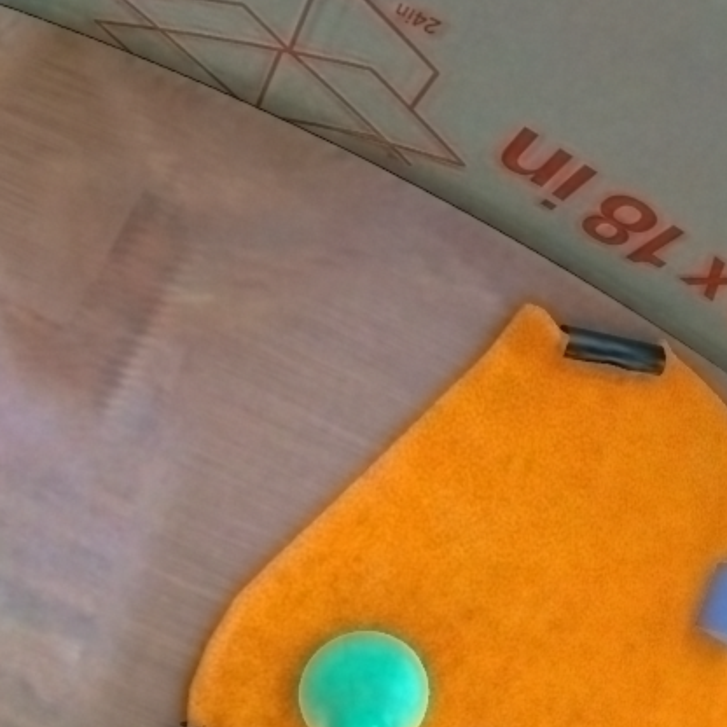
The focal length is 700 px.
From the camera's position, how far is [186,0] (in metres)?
0.212

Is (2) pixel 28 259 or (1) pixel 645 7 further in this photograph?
(2) pixel 28 259

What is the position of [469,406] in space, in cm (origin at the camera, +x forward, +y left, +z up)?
(24.3, -3.7, -1.5)

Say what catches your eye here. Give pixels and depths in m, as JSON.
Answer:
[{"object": "green pear", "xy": [360, 689], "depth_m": 0.182}]

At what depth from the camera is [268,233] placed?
237mm

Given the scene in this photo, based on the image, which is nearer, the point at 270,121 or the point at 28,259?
the point at 28,259

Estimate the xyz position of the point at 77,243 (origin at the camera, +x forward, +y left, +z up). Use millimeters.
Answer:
(219, 96, 41)

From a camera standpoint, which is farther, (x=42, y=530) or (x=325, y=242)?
(x=325, y=242)

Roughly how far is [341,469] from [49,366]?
103mm

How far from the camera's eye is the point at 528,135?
0.220m

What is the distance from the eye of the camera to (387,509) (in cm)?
23.1

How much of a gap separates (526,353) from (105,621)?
17.5 cm

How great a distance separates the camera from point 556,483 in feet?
0.818

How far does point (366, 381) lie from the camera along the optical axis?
0.238 metres

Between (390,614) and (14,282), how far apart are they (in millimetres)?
170

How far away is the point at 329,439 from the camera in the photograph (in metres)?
0.232

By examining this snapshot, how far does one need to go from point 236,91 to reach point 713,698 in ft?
1.060

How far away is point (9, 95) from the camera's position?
0.220 metres
